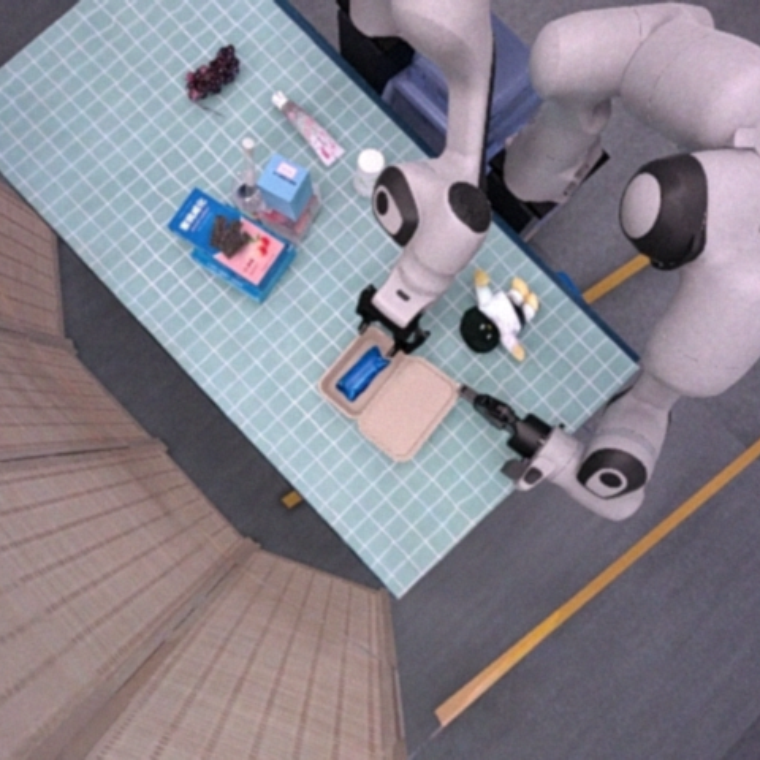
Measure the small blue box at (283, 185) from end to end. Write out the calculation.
Actual span ≈ 10.1 cm
Edge pixels: (262, 173), (308, 199)
Apparent span = sqrt((308 - 262)^2 + (199 - 173)^2) = 53 px
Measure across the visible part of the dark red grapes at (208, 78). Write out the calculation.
Actual span ≈ 13.2 cm
Edge pixels: (187, 95), (235, 58)
Apparent span = sqrt((235 - 187)^2 + (95 - 58)^2) = 61 px
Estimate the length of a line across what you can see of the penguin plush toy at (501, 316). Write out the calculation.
Actual span ≈ 12.1 cm
Edge pixels: (470, 308), (525, 323)
Apparent span = sqrt((525 - 470)^2 + (323 - 308)^2) = 57 px
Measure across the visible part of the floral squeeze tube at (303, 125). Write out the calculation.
Actual span ≈ 15.5 cm
Edge pixels: (283, 106), (337, 159)
Apparent span = sqrt((337 - 283)^2 + (159 - 106)^2) = 76 px
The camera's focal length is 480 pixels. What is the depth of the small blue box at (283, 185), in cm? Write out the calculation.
Depth = focal length * actual span / apparent span = 480 * 10.1 / 53 = 91.5 cm
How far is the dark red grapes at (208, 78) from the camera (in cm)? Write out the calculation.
Depth = focal length * actual span / apparent span = 480 * 13.2 / 61 = 103.9 cm
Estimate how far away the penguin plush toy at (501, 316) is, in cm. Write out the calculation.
Depth = focal length * actual span / apparent span = 480 * 12.1 / 57 = 101.9 cm
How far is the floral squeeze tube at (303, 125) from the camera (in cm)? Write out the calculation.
Depth = focal length * actual span / apparent span = 480 * 15.5 / 76 = 97.9 cm
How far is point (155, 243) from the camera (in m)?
1.01
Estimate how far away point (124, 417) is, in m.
1.64
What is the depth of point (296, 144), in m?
1.04
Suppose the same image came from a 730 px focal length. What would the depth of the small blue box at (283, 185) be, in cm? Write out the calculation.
Depth = focal length * actual span / apparent span = 730 * 10.1 / 53 = 139.1 cm
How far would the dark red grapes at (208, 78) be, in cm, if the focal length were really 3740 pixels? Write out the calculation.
Depth = focal length * actual span / apparent span = 3740 * 13.2 / 61 = 809.3 cm
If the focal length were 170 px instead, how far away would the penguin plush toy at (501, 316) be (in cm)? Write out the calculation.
Depth = focal length * actual span / apparent span = 170 * 12.1 / 57 = 36.1 cm
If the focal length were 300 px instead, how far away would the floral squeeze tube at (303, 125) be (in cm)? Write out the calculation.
Depth = focal length * actual span / apparent span = 300 * 15.5 / 76 = 61.2 cm
